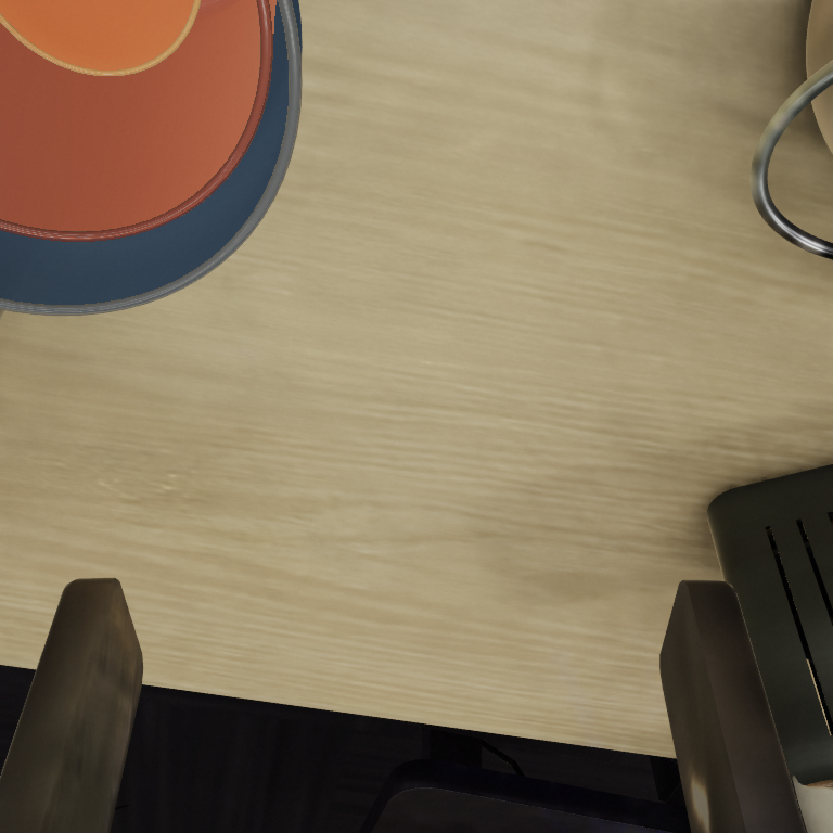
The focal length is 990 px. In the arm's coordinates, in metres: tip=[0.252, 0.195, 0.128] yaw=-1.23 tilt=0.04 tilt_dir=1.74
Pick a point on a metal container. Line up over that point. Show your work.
Metal container: pixel (817, 34)
Spot straight below the gripper: (431, 98)
Gap right in the image: about 0.087 m
Gap up in the image: about 0.025 m
Image right, in the arm's axes = (cos(yaw), sin(yaw)) = (cos(-1.23), sin(-1.23)) = (0.334, -0.942)
Image up, in the arm's axes = (-sin(yaw), cos(yaw)) = (0.942, 0.334)
Move = gap right * image right + gap up * image up = 0.087 * (0.334, -0.942) + 0.025 * (0.942, 0.334) = (0.053, -0.074) m
Goal = tip + move = (0.252, 0.195) + (0.053, -0.074) = (0.305, 0.121) m
Length of the move = sqrt(0.053^2 + (-0.074)^2) = 0.091 m
Lined up before moving (within 0.02 m)? 0.091 >= 0.02, so no
